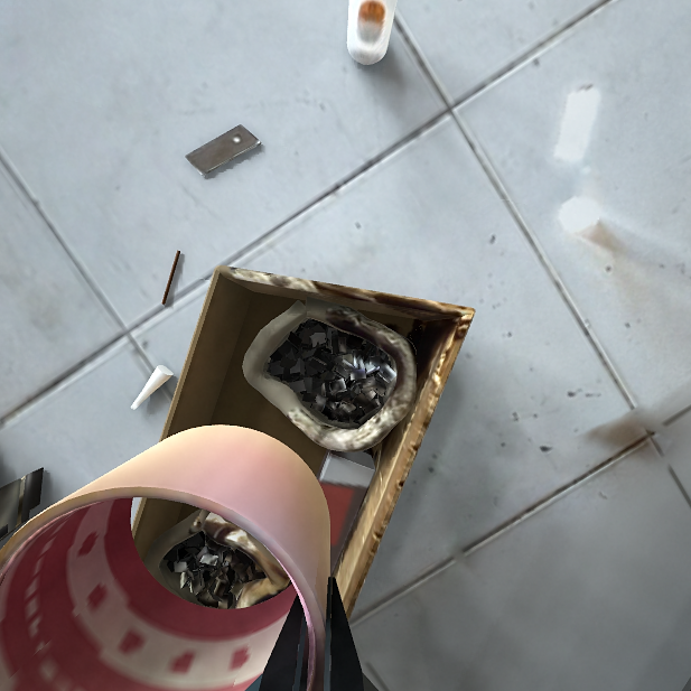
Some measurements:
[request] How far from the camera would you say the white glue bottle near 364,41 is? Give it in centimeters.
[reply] 18.9 cm.
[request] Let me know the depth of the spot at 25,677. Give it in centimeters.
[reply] 6.6 cm.
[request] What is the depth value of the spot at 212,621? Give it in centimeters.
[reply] 10.5 cm.
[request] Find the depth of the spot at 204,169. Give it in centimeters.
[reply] 20.4 cm.
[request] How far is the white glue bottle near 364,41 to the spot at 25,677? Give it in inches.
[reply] 13.0 in.
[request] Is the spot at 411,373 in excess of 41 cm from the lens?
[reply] No.
